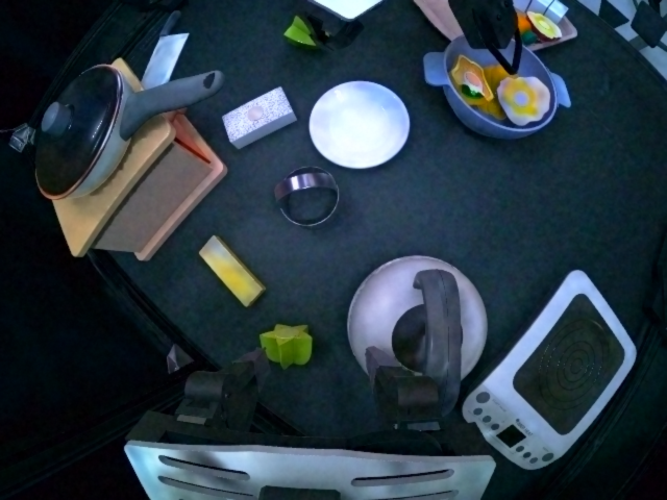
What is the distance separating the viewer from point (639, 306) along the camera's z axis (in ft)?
0.788

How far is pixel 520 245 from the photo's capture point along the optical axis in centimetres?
26.9

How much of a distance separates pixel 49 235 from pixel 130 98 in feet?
0.847

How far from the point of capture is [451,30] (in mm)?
290

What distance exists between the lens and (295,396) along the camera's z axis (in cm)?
28.6

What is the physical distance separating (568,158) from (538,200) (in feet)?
0.238

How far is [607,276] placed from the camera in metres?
0.252

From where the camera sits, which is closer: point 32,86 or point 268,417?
point 268,417

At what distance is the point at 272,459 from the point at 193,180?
10.83 inches

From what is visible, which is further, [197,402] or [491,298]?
[491,298]

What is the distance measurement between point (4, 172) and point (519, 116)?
27.14 inches

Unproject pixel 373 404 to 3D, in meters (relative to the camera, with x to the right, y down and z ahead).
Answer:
(0.039, 0.152, 0.277)

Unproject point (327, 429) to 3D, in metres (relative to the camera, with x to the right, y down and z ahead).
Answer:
(-0.006, 0.184, 0.280)

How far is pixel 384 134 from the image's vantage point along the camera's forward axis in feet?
0.951

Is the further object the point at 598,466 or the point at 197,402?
the point at 598,466

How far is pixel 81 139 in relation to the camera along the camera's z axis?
0.161 metres

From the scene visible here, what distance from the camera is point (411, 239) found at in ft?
0.930
